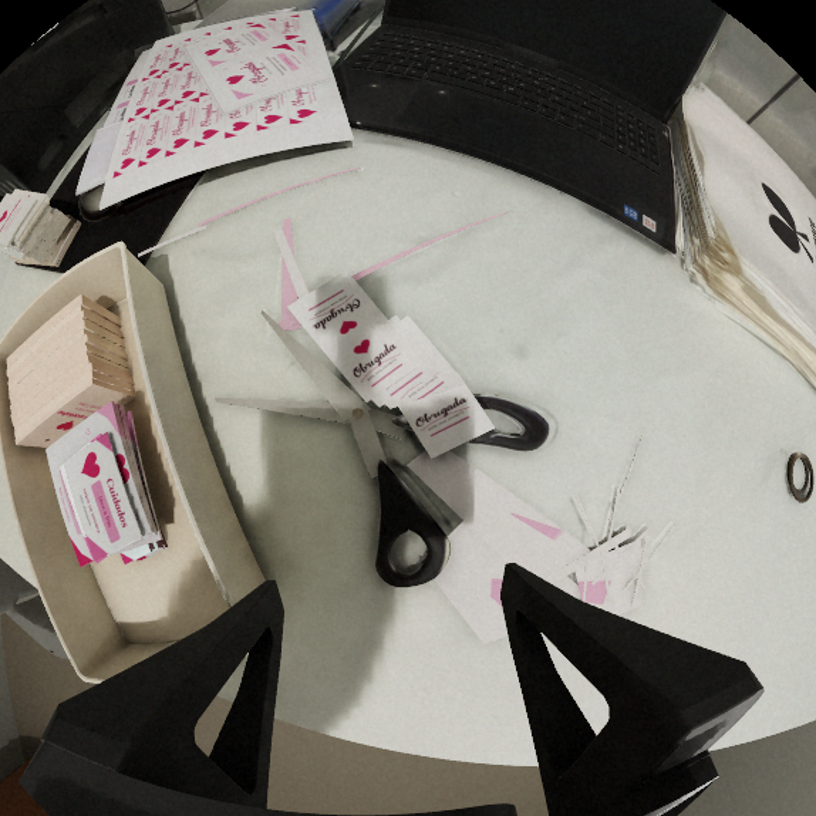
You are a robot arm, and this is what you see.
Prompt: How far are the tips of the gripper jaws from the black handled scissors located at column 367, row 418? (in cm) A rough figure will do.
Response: 14 centimeters.

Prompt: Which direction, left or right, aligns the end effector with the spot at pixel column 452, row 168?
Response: Right.

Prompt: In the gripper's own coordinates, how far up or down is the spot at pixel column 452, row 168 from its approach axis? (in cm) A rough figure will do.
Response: For the arm to point straight at the spot at pixel column 452, row 168, its up/down shift in the gripper's own frame is 20 centimeters up.

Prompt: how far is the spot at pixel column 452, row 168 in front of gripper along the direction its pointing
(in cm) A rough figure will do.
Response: 23 centimeters.

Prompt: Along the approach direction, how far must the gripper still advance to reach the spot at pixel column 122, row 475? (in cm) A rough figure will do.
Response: 8 centimeters.

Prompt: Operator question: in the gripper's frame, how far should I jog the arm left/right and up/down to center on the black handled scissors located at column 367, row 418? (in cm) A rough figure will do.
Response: 1 centimeter left / 1 centimeter up.

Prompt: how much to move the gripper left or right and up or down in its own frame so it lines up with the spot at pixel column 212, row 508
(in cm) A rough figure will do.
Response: The gripper should go 10 centimeters left and 2 centimeters down.

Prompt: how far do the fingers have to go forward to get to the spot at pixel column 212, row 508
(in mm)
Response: 85 millimeters.

